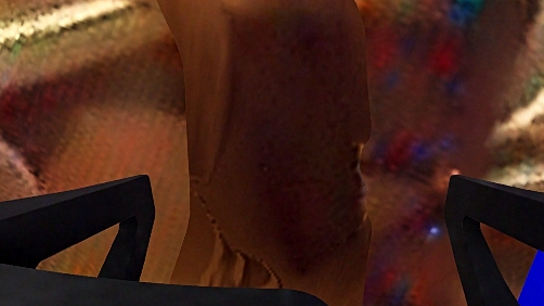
Prompt: I'm trying to aim at the spot at pixel (489, 66) — tell me the sideways and up/down shift.
A: 0.06 m left; 0.03 m up
B: 0.06 m right; 0.03 m up
C: 0.06 m right; 0.03 m down
D: 0.06 m left; 0.03 m down
Response: B

Prompt: fingers -> the spot at pixel (539, 276): lateral, vertical, depth?
A: 0.13 m left; 0.08 m up; 0.04 m forward
B: 0.13 m left; 0.08 m down; 0.04 m forward
C: 0.13 m right; 0.08 m down; 0.04 m forward
D: 0.13 m right; 0.08 m up; 0.04 m forward
Response: C

Prompt: Tell me how far into the scene the spot at pixel (489, 66) sits, measured from the camera.
A: 0.26 m
B: 0.13 m
C: 0.51 m
Response: B

